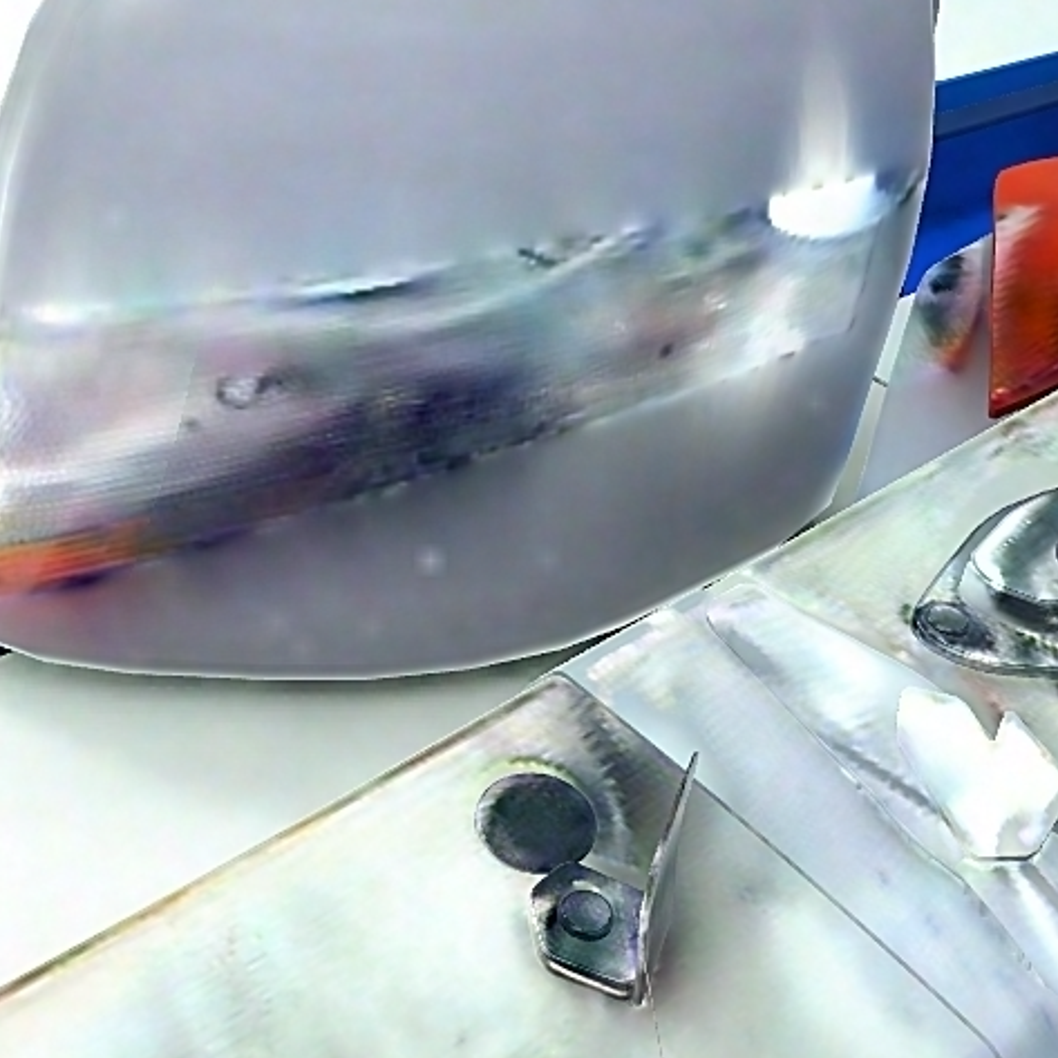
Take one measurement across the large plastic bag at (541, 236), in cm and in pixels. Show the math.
Actual span ≈ 33.5 cm
Edge pixels: (2, 96), (890, 328)
Span in pixels = √((890 − 2)² + (328 − 96)²) = 918 px
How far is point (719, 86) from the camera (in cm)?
46.6
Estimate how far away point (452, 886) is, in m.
0.194
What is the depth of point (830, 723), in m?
0.222
